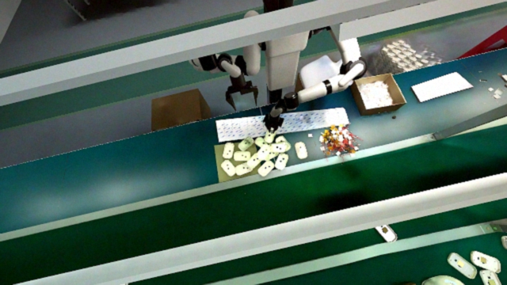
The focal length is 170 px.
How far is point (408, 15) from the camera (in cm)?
46.4
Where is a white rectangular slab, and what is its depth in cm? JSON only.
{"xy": [426, 89], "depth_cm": 104.2}
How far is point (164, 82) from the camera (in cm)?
228.1
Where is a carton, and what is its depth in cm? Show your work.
Pixel: (186, 105)
Edges: (151, 115), (206, 102)
Size in pixels = sqrt((206 - 151)^2 + (115 - 102)^2) = 57 px
Actual size: about 54.9 cm
Distance = focal length * actual size / size in pixels = 170 * 54.9 / 57 = 163.7 cm
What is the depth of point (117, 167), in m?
1.073
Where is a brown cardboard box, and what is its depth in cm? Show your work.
Pixel: (389, 78)
Edges: (374, 76), (381, 113)
Size in pixels = sqrt((381 - 374)^2 + (113 - 76)^2) = 38 px
Actual size: about 23.6 cm
Distance = focal length * actual size / size in pixels = 170 * 23.6 / 38 = 105.6 cm
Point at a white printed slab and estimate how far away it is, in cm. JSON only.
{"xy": [327, 117], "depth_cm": 104.6}
